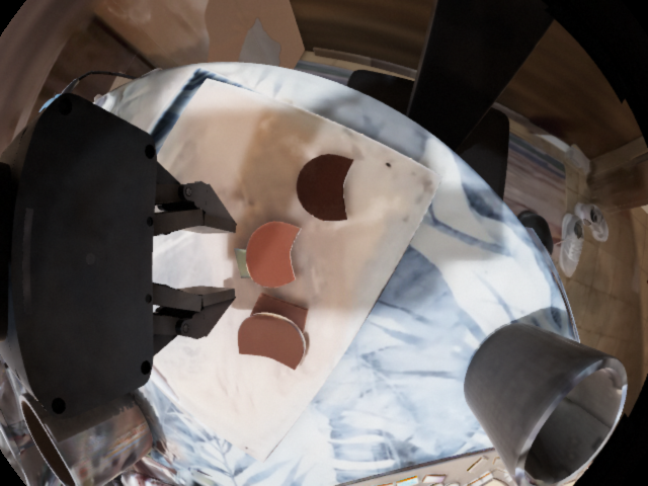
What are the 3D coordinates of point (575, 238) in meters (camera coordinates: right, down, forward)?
(1.027, -0.019, 0.735)

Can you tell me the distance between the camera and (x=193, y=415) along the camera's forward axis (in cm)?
18.0

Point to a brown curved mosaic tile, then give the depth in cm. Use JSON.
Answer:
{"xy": [326, 203], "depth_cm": 17.1}

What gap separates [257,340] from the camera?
167 millimetres

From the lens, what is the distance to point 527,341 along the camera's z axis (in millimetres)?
117

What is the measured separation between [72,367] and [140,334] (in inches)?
1.05

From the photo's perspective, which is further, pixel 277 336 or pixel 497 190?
pixel 497 190

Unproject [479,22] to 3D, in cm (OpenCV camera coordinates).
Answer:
(19.9, -28.2, 21.3)

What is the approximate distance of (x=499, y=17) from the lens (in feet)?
0.618

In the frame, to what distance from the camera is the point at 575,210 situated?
794mm

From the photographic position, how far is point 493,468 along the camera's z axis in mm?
139

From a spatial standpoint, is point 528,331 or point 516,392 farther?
point 528,331

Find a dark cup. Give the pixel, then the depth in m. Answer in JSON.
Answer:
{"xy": [567, 405], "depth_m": 0.100}

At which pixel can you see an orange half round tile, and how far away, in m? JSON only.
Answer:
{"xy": [271, 262], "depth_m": 0.171}

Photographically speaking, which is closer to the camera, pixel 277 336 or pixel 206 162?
pixel 277 336

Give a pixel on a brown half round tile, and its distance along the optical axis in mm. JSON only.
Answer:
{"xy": [266, 329], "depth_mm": 166}

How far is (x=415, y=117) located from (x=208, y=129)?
0.472 meters

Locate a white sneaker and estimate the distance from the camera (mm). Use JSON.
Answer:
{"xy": [574, 251], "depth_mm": 739}

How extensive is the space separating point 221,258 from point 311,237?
0.069 m

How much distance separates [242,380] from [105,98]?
0.356 meters

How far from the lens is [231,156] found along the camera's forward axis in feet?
0.615

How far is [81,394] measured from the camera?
0.038 m
